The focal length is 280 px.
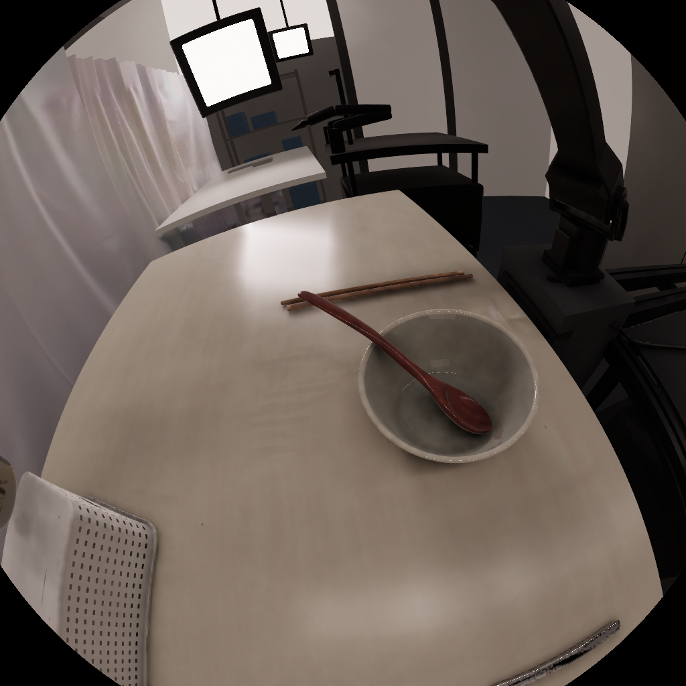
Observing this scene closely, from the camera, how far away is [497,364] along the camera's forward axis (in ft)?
0.664

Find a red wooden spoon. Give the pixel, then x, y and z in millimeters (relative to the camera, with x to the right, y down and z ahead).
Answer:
(449, 400), at (79, 43, 196)

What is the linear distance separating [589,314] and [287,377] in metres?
0.330

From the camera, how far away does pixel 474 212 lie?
4.612 feet

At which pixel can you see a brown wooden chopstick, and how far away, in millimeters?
(400, 286), 333 millimeters

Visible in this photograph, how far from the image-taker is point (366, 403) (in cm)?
17.3

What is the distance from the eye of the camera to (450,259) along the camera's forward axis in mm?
370

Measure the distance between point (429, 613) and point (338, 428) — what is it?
0.163 m

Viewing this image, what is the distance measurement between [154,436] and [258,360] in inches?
5.82

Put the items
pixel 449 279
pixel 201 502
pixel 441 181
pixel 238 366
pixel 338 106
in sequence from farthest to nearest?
1. pixel 441 181
2. pixel 338 106
3. pixel 449 279
4. pixel 238 366
5. pixel 201 502

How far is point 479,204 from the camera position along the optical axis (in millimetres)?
1371

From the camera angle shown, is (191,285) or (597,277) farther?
(191,285)

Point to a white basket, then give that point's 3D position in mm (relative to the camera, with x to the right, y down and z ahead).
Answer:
[68,506], at (-191, 113, 104)

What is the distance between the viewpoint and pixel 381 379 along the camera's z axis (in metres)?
0.213

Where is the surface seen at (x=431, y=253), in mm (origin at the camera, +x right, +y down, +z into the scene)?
(130, -132, 388)

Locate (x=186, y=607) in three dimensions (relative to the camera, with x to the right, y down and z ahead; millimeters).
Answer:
(-122, 207, 124)

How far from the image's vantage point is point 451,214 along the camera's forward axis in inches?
55.82

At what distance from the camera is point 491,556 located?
132mm

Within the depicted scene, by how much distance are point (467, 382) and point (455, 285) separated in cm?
15.1

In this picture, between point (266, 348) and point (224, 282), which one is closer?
point (266, 348)
